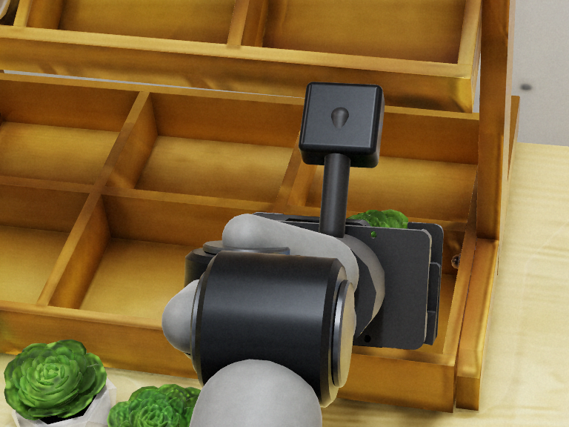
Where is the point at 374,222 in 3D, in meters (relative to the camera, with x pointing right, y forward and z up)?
(0.055, 0.788, -0.005)

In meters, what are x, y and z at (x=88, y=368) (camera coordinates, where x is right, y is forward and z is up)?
(-0.122, 0.806, -0.096)

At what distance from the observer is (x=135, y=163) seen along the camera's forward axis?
98.2 cm

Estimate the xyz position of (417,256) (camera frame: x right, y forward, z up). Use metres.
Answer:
(0.072, 0.701, -0.023)

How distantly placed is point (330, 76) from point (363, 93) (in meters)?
0.049

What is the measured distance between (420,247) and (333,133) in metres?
0.078

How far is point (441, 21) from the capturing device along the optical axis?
0.774 metres

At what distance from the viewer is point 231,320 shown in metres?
0.533

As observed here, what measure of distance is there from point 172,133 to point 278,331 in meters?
0.512

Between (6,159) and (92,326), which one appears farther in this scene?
(6,159)

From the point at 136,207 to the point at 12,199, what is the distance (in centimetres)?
9.6

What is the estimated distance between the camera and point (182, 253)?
930 millimetres

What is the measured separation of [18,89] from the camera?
1027mm

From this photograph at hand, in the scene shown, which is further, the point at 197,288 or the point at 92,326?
the point at 92,326

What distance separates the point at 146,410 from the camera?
2.514 ft

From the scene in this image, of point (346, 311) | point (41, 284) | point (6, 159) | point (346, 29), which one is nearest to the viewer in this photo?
point (346, 311)

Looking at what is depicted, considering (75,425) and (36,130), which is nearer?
(75,425)

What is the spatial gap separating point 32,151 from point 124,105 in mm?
83

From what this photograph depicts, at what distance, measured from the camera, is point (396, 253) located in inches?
27.66

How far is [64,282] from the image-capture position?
0.868 metres

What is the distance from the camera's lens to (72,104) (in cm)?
102.5

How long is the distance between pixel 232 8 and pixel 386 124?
0.208 m

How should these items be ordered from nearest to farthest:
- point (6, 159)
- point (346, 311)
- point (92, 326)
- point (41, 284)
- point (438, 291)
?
point (346, 311) → point (438, 291) → point (92, 326) → point (41, 284) → point (6, 159)
